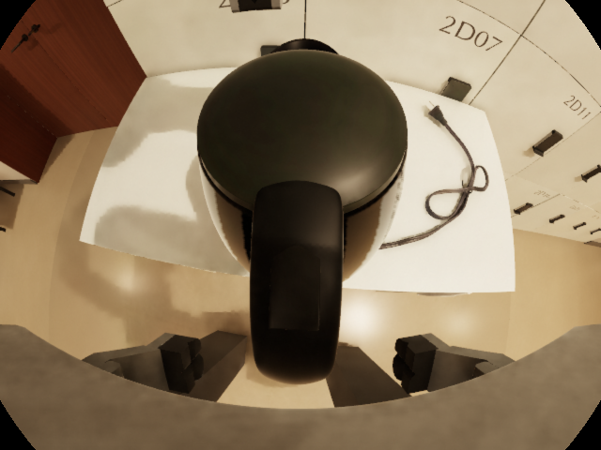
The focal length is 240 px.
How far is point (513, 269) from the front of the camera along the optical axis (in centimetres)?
30.4

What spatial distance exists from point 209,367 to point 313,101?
0.650 metres

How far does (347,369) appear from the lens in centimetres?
64.2

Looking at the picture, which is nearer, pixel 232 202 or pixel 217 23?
pixel 232 202

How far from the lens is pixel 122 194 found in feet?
1.094

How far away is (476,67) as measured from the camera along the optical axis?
306mm

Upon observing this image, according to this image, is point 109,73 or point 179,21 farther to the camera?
point 109,73

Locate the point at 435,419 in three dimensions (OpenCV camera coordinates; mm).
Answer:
(22, 31, 25)

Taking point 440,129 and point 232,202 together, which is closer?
point 232,202

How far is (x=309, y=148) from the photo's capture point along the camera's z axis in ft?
0.306

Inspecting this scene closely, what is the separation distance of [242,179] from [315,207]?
0.032 meters

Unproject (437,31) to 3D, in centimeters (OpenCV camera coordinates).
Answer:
(23.2, -33.0, 26.5)

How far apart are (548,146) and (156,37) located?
102.3 centimetres

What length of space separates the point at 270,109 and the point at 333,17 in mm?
356

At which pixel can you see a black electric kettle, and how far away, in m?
(299, 208), 0.090 m

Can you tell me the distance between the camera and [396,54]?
34.1 centimetres

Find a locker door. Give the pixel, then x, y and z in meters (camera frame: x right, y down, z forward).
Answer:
[520, 104], at (0.510, -0.279, 0.336)

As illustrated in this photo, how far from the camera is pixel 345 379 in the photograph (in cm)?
56.4

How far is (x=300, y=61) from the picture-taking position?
0.352ft

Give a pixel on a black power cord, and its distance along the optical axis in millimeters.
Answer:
(436,110), 357 millimeters
